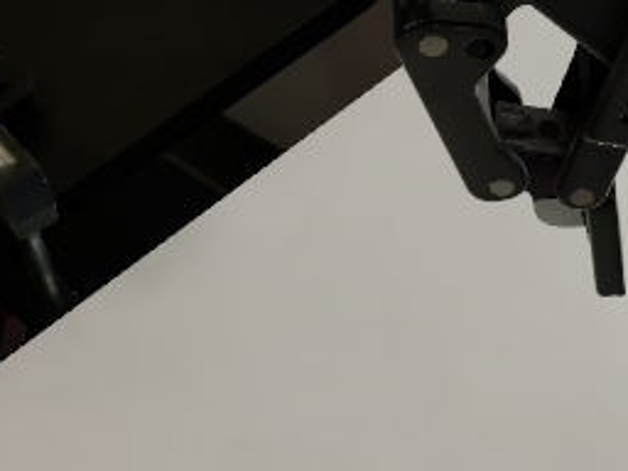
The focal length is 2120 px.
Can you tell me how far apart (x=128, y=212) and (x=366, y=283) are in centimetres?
133.9

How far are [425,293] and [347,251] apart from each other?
40 mm

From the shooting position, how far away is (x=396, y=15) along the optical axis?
1.451 ft

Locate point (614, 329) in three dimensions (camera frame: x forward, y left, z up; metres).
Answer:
(0.757, -0.108, -0.034)

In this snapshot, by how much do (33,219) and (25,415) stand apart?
0.073 m

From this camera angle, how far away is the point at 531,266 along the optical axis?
2.584 feet

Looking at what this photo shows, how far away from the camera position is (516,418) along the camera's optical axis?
73.6cm

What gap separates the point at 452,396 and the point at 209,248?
0.128m

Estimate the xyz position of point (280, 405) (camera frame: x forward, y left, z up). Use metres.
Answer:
(0.759, 0.012, -0.061)

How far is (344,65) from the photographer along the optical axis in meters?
1.708

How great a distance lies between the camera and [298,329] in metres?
0.785

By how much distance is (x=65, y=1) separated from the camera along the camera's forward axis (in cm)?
92.7

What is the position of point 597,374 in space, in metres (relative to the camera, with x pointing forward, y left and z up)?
(0.744, -0.100, -0.049)

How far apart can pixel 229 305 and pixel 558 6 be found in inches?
15.02

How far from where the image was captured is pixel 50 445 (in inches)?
30.12

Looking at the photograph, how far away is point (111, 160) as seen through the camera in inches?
33.31

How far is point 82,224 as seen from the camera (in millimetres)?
2118
